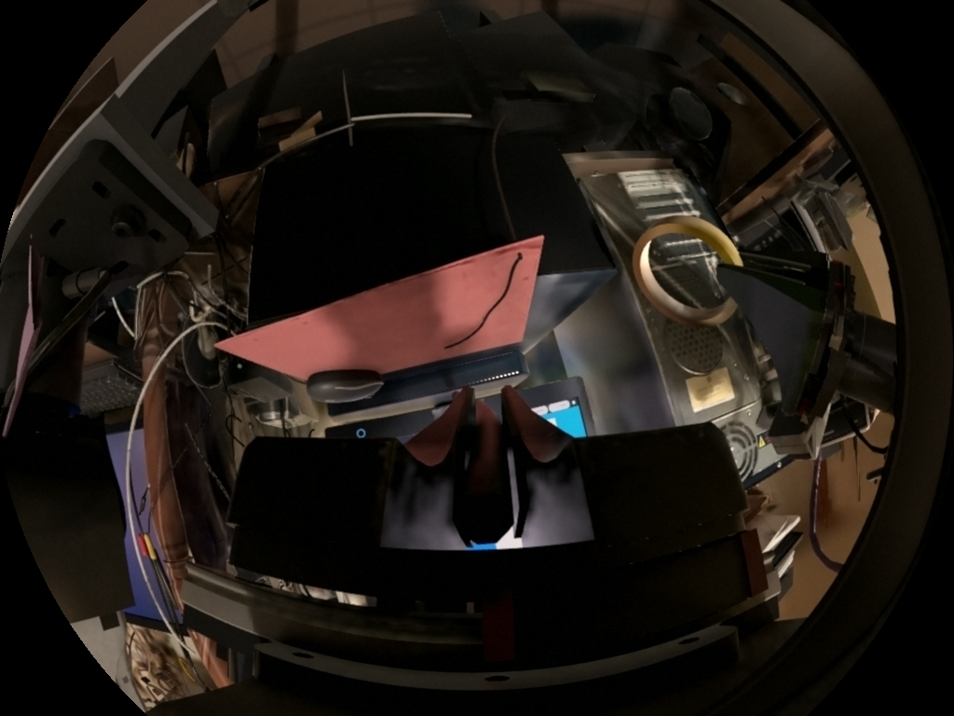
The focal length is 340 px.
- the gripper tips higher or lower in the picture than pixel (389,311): Lower.
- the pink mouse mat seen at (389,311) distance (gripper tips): 131 millimetres.
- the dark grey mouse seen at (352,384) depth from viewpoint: 356 millimetres.
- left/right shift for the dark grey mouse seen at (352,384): 140 millimetres left.
